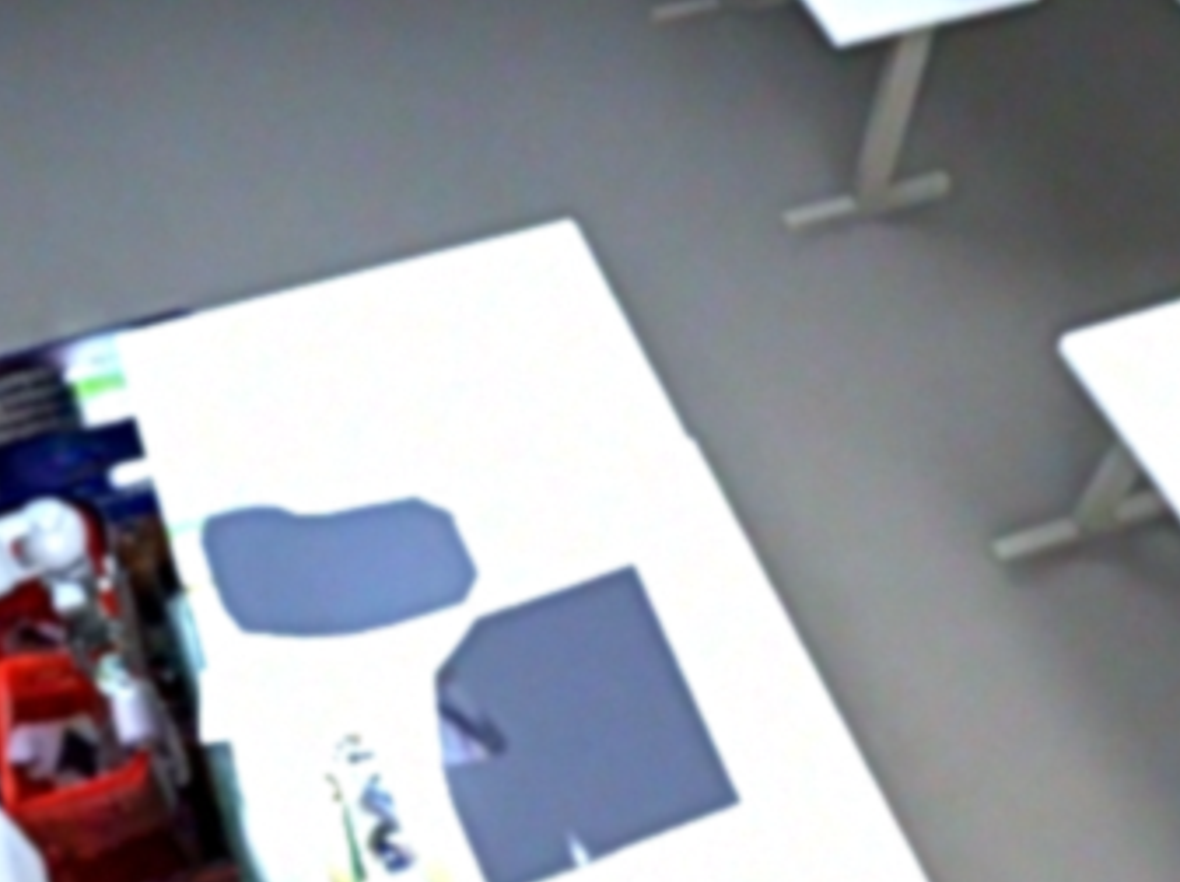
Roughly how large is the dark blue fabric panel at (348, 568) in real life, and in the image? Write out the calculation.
Real size: about 45.8 cm
Endpoints: (210, 577), (475, 560)
Size in pixels = sqrt((475 - 210)^2 + (577 - 560)^2) = 266 px
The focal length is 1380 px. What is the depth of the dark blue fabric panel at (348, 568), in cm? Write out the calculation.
Distance = focal length * real size / size in pixels = 1380 * 45.8 / 266 = 237.6 cm
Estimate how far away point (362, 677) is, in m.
2.289
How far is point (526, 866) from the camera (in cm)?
212.0
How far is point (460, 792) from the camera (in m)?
2.180
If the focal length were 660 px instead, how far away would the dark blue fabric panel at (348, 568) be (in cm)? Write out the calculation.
Distance = focal length * real size / size in pixels = 660 * 45.8 / 266 = 113.6 cm
